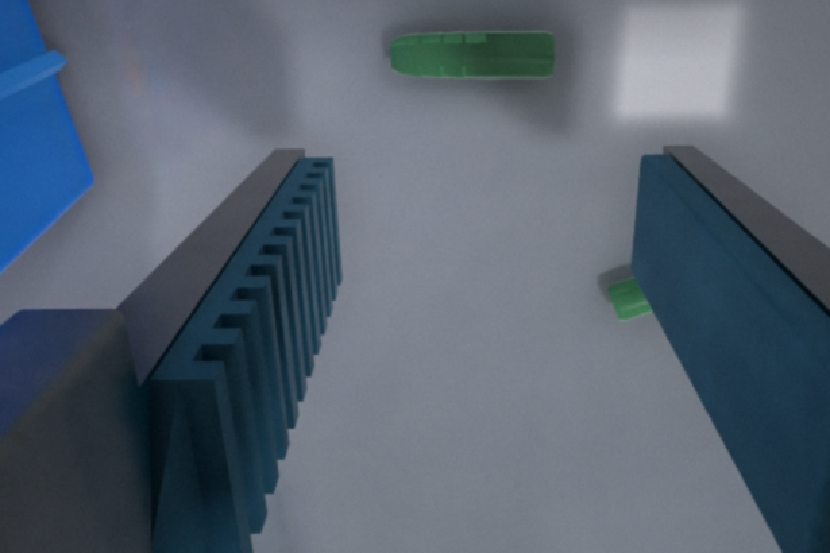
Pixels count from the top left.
depth reading for the green cylinder at 463,64:
104 millimeters.
the green cylinder at 463,64 overall length:
24 millimeters.
